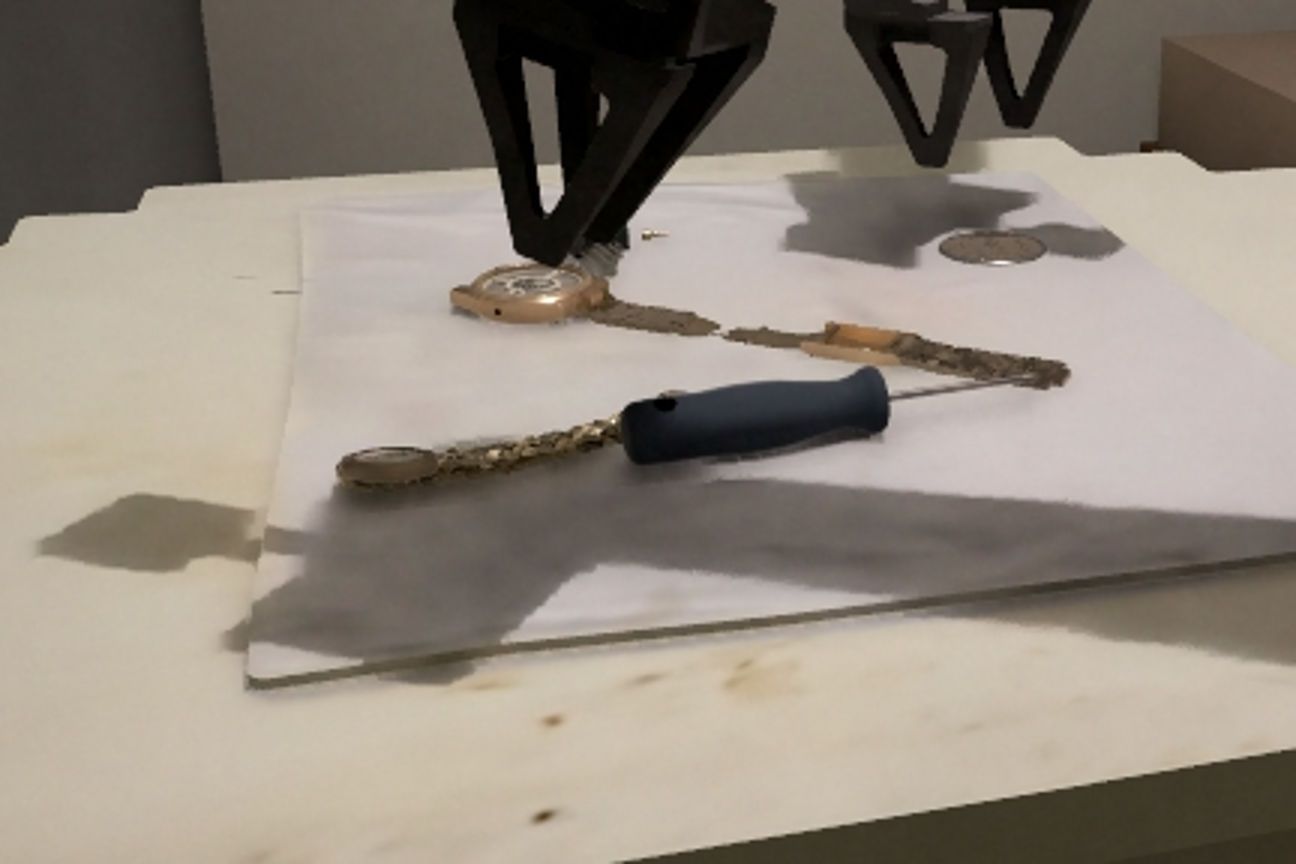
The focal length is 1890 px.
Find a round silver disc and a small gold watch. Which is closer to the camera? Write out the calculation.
Round silver disc: pixel (979, 250), depth ≈ 90.7 cm
Small gold watch: pixel (586, 436), depth ≈ 67.8 cm
Depths: 67.8 < 90.7
Answer: small gold watch
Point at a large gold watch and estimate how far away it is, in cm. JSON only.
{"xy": [556, 301], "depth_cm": 81.9}
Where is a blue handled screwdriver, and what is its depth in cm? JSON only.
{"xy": [661, 427], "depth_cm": 66.1}
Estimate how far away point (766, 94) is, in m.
2.87
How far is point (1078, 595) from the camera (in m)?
0.58
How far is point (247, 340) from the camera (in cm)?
81.9
